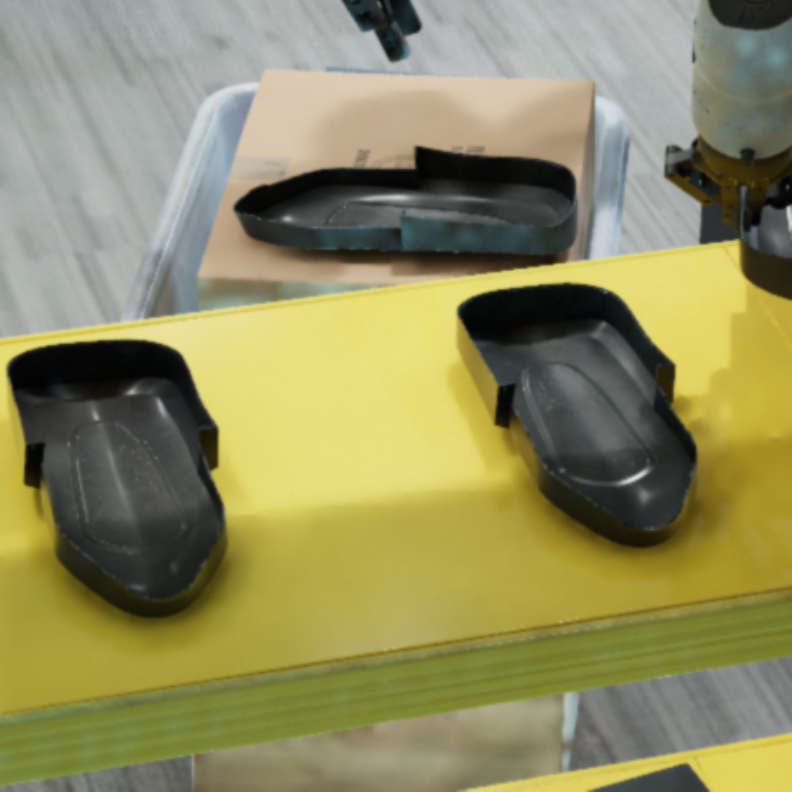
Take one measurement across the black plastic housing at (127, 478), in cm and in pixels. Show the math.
Physical size ≈ 12.8 cm
Opposite edges: (33, 486), (208, 472)
Apparent size = √((208 - 33)² + (486 - 472)²) = 176 px
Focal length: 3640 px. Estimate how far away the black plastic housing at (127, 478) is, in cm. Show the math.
Depth = focal length × physical size / apparent size = 3640 × 12.8 / 176 = 264.7 cm
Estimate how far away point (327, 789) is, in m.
3.563
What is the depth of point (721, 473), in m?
2.764
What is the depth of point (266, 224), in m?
3.380
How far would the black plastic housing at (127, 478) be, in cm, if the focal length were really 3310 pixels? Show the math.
Depth = focal length × physical size / apparent size = 3310 × 12.8 / 176 = 240.7 cm
